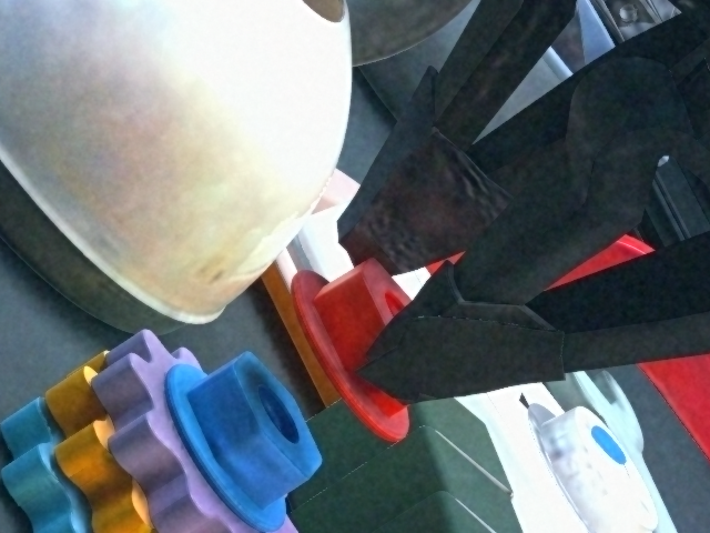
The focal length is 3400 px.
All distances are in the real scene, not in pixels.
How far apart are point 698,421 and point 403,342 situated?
251mm

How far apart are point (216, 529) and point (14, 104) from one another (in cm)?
10.5

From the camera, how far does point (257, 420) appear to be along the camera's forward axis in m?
0.590

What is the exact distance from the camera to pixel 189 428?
1.938ft

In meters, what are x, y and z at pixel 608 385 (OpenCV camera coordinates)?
(0.075, 0.035, 1.010)

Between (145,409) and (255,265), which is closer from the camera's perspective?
(145,409)

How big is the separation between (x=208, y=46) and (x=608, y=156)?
0.474ft

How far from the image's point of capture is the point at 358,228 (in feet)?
1.963

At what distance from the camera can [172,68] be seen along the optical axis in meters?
0.652

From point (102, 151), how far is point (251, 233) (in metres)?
0.042

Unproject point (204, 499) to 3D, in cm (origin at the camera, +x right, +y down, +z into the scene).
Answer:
(-2.6, 4.0, 58.5)

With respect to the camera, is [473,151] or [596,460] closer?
[473,151]

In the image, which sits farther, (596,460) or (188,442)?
(596,460)

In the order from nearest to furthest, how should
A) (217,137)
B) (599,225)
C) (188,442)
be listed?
(599,225), (188,442), (217,137)

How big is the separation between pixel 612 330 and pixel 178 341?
180 millimetres

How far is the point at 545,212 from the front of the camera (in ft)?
1.799

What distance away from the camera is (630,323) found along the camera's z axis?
1.833 ft

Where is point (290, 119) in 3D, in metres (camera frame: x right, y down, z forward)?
(-0.013, -0.029, 0.673)

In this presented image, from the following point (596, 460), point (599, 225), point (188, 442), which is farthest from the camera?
point (596, 460)

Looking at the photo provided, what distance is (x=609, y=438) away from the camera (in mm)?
825

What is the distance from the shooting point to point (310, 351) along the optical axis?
2.568 feet

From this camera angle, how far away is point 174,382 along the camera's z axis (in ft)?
1.961

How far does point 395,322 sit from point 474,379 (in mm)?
16
